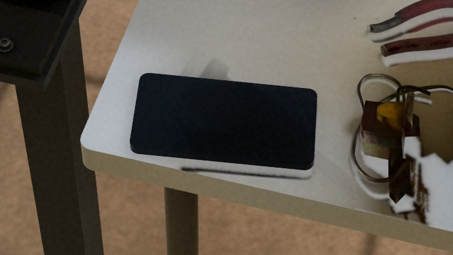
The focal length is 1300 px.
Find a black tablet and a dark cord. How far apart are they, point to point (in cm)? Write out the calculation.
Black tablet: pixel (201, 129), depth ~ 109.7 cm
Dark cord: pixel (399, 90), depth ~ 113.3 cm
Offset in the image plane ~ 17.3 cm
Depth offset = 113.3 - 109.7 = 3.6 cm
Total distance = sqrt(offset in the image plane**2 + depth offset**2) = sqrt(17.3**2 + 3.6**2) = 17.7 cm
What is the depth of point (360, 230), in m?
1.081
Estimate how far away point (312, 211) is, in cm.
107.7
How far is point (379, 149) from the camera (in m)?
1.086
